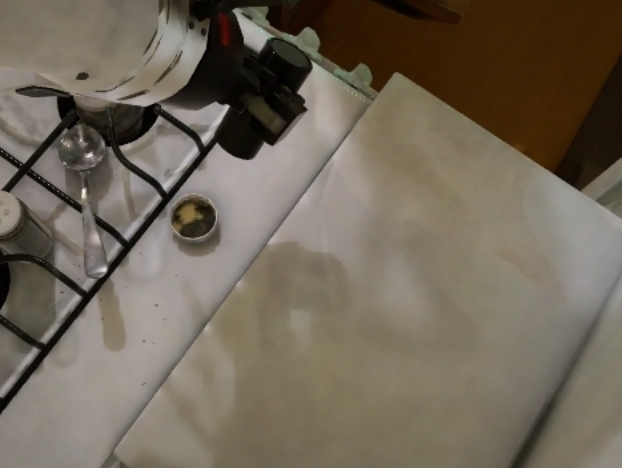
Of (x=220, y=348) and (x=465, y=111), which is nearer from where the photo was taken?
(x=220, y=348)

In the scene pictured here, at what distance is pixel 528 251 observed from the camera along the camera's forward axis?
0.693 m

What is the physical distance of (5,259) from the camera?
0.649 metres

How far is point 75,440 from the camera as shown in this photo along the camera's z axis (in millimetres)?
637

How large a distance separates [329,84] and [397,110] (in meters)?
0.074

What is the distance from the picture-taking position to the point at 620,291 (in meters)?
0.667

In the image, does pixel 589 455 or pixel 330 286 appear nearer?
pixel 589 455

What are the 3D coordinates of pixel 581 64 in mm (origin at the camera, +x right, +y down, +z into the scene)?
(667, -417, 1853)

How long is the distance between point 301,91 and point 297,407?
1.005 feet

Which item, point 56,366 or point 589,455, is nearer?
point 589,455

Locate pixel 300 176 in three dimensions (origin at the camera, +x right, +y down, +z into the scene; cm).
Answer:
(-1.0, -5.5, 71.6)

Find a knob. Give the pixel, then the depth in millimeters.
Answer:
(364, 76), 803 millimeters

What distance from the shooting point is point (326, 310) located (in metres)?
0.667

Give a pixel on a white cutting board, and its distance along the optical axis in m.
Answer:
(433,390), 0.652 m

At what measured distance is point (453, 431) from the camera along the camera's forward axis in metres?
0.643

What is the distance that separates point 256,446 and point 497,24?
1509mm

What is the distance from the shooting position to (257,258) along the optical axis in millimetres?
678

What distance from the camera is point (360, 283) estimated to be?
2.216 feet

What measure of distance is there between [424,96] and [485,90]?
3.754ft
